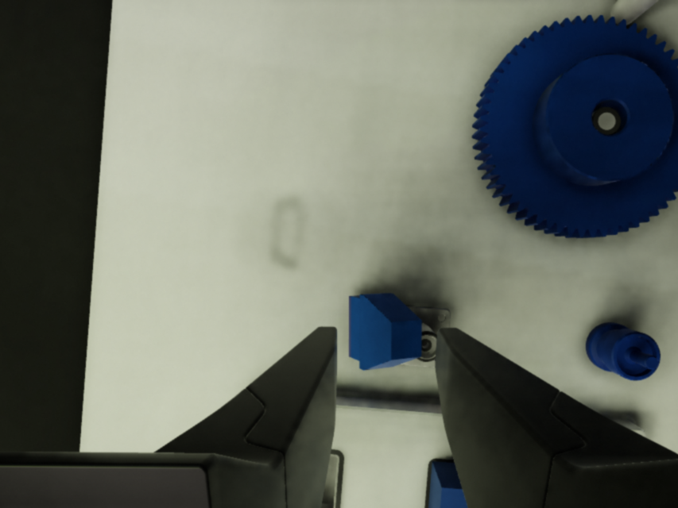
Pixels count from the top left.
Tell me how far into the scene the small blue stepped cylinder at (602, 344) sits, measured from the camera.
Roughly 5.7in
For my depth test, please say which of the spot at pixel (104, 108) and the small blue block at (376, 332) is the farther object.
The spot at pixel (104, 108)
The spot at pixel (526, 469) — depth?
Roughly 2.6in
